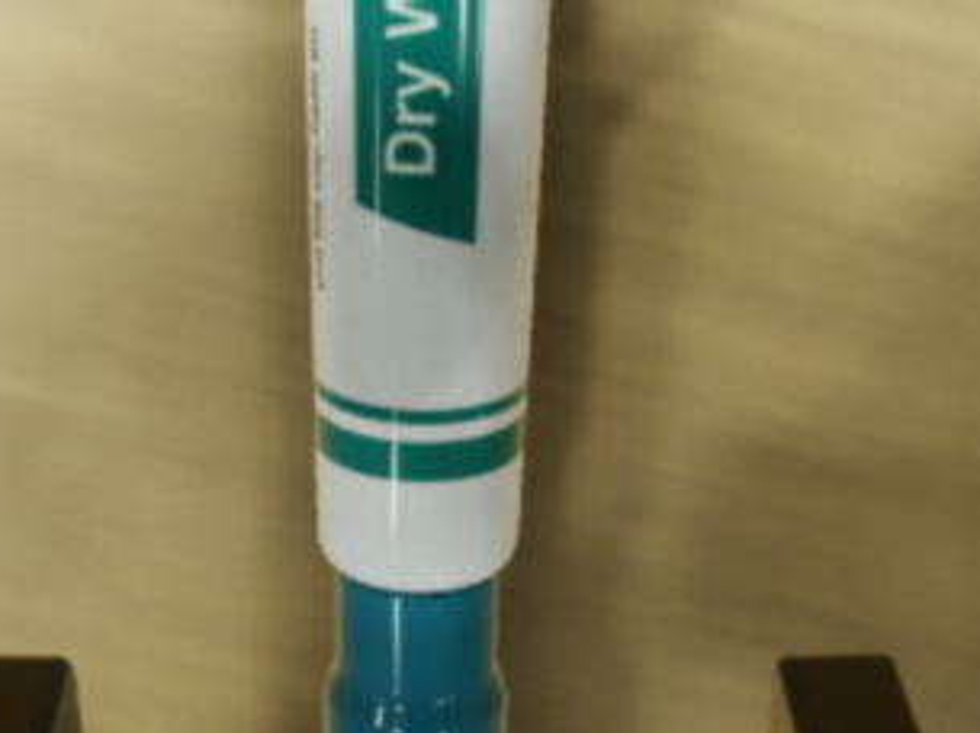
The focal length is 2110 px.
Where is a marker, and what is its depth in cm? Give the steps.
Pixel: (387, 85)
Edges: (312, 295), (532, 295)
Span in the image = 532 − 312 = 220 px
Real span ≈ 1.7 cm
Depth = focal length × real span / span in the image = 2110 × 1.7 / 220 = 16.3 cm
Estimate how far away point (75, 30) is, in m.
0.167
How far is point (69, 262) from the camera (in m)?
0.176
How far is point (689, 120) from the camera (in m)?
0.171
